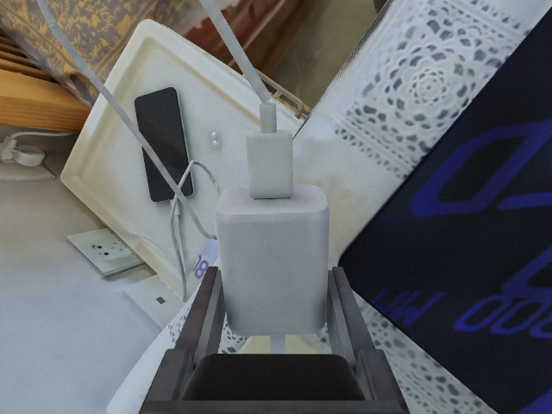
Give me the depth of the white charger plug at (279,260). In m, please. Answer: ~0.118 m
Please tell me the depth of the white charging cable at (109,96) as seen from the camera. In m, please. Answer: ~0.178 m
Give me the range from the camera to the surface at (304,327). In m, please. Answer: ~0.131 m
Depth of the surface at (479,228) from the viewer (m)? Answer: ~0.201 m
If you stretched a string from the white charger plug at (279,260) straight to the white charging cable at (109,96), how long would it be (m)? Answer: ~0.130 m
